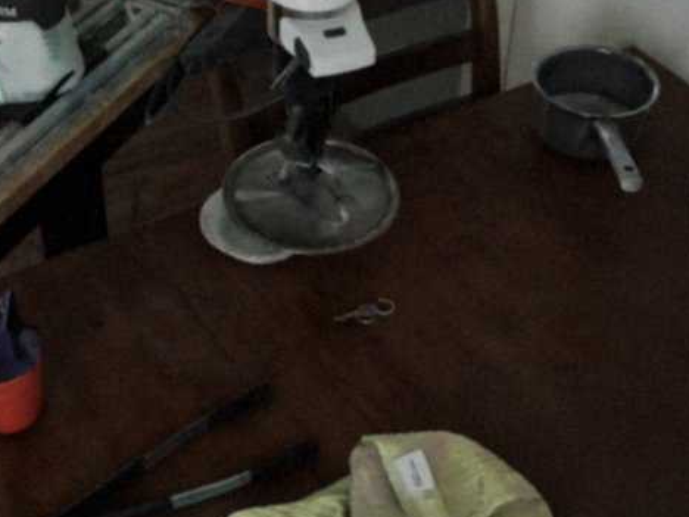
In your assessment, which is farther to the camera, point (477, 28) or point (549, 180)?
point (477, 28)

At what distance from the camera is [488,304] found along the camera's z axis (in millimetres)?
1374

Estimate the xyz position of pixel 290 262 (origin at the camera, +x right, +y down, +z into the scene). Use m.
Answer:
(-0.060, 0.005, 1.413)

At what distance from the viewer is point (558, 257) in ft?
4.697

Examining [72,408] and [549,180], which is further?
[549,180]

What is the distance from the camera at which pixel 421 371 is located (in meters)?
1.300

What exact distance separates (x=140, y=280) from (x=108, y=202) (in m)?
1.298

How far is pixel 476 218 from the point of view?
147.6cm

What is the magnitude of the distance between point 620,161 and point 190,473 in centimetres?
57.5

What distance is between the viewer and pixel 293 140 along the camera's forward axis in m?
1.256

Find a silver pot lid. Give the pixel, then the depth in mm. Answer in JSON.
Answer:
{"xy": [318, 223], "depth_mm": 1342}

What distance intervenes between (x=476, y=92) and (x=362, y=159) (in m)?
0.358

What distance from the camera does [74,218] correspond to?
5.355ft

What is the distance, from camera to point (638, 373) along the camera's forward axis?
51.42 inches

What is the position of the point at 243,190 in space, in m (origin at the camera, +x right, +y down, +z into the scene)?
(-0.109, -0.073, 1.376)

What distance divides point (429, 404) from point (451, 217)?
28.6 centimetres

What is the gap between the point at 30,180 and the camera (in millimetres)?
1493

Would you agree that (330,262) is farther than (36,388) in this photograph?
Yes
